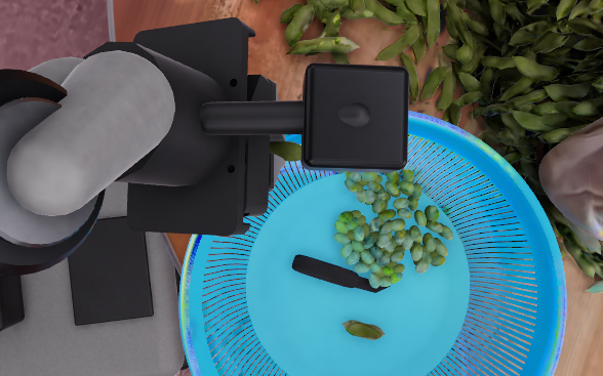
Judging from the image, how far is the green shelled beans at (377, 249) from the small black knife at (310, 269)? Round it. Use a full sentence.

In the real scene, the green shelled beans at (377, 249) and the small black knife at (310, 269) are separated by 6 centimetres, point to point.

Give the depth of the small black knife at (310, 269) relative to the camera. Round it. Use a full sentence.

Along the camera's viewing axis, the small black knife at (310, 269) is 43 centimetres out.

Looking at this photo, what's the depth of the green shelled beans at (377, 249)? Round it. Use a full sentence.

Looking through the camera, the green shelled beans at (377, 249) is about 44 centimetres away.

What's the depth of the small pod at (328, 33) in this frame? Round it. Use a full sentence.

Relative to the camera, the small pod at (328, 33) sits at a depth of 44 centimetres.

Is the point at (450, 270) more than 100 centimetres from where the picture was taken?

No.

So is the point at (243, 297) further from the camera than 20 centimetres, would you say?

Yes.

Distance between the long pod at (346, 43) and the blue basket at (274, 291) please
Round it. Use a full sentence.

The distance from the long pod at (346, 43) to the blue basket at (274, 291) is 23 centimetres.

